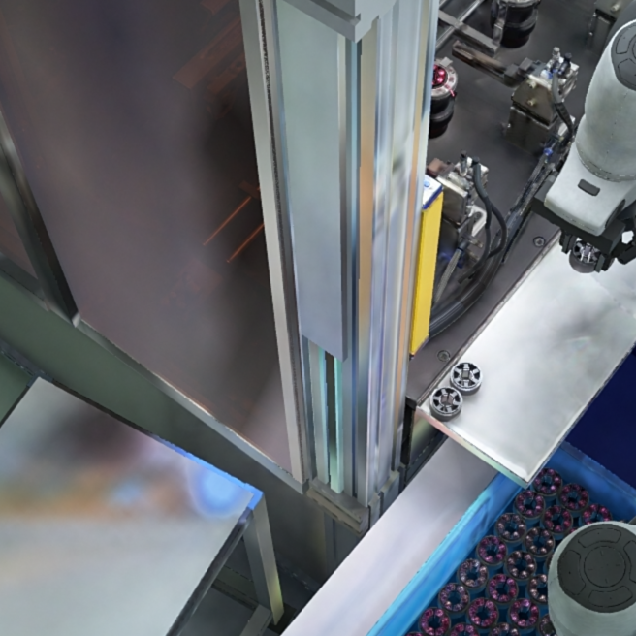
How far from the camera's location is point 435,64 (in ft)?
5.008

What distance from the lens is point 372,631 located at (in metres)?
1.369

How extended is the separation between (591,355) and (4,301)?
1005 mm

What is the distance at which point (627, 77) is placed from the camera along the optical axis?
3.704 ft

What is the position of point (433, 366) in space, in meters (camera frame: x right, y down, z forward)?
(0.131, 0.055, 1.439)

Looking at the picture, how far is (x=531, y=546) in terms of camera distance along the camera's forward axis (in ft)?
4.747

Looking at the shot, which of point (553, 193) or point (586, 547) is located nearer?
point (586, 547)

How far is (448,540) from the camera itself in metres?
1.416

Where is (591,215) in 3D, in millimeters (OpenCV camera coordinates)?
(263, -98, 1229)

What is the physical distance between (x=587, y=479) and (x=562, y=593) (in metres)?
0.495

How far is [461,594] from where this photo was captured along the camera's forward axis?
1.426 m

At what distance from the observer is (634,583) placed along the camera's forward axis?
97.0cm

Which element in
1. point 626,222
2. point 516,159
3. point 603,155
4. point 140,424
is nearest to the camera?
point 603,155

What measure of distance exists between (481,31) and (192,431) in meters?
0.699

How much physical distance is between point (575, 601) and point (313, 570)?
3.452 feet

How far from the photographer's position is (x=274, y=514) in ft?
6.240

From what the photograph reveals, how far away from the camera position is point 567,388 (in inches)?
56.63

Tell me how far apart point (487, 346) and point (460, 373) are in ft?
0.197

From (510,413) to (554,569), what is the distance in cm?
42.8

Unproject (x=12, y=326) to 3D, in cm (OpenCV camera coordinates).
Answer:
(-51.4, 1.4, 213.7)

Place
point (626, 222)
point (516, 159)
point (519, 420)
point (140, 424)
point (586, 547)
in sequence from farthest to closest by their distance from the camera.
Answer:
1. point (140, 424)
2. point (516, 159)
3. point (519, 420)
4. point (626, 222)
5. point (586, 547)

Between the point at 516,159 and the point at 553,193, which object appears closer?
the point at 553,193

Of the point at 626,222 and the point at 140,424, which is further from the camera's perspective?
the point at 140,424
